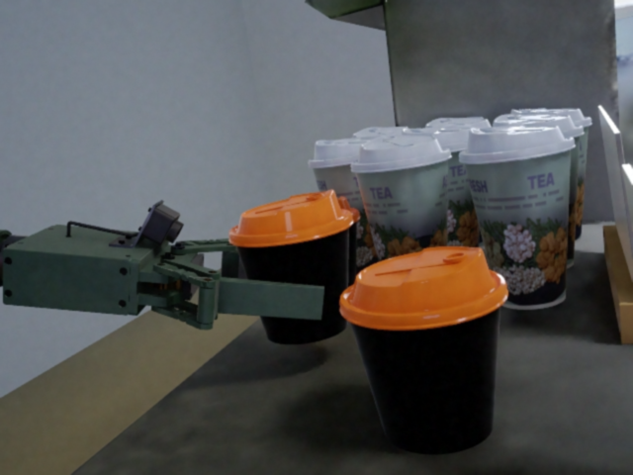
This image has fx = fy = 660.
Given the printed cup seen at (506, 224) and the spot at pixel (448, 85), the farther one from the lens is the spot at pixel (448, 85).
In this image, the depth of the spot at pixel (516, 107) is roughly 803mm.
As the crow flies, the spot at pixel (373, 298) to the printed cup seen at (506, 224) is 229mm.
